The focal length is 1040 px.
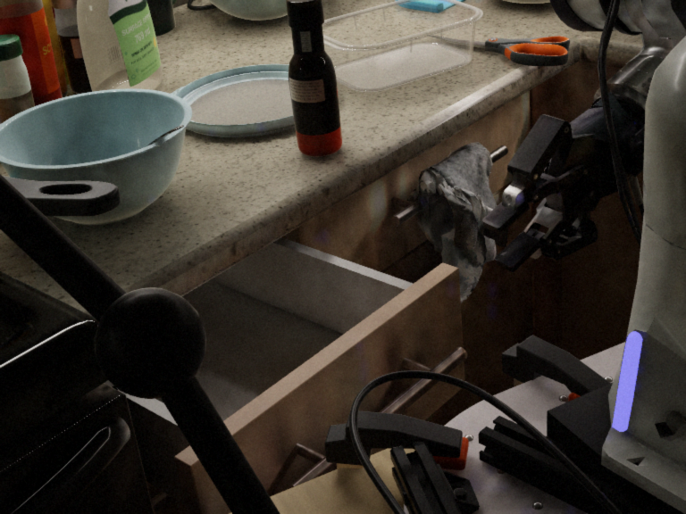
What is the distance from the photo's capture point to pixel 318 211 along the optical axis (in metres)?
0.988

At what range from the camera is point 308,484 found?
2.308ft

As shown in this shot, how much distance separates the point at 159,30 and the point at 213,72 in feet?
0.641

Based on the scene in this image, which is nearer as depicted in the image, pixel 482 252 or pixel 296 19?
pixel 296 19

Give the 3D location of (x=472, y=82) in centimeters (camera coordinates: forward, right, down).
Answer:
(118.1, 14.8, -19.8)

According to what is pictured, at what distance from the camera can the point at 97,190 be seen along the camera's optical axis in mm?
652

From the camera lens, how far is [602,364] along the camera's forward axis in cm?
77.5

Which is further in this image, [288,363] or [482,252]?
[482,252]

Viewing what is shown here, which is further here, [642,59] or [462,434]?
[642,59]

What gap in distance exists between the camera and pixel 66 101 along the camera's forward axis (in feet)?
3.323

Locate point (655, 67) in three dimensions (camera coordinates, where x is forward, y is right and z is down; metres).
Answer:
(0.920, 0.276, -0.168)

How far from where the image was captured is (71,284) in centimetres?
40.8

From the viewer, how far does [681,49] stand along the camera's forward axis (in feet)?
1.815

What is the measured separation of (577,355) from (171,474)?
0.870 m

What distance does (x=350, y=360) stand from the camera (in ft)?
2.664

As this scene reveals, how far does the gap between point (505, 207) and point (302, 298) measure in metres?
0.237

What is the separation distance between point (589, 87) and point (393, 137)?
1.252 feet
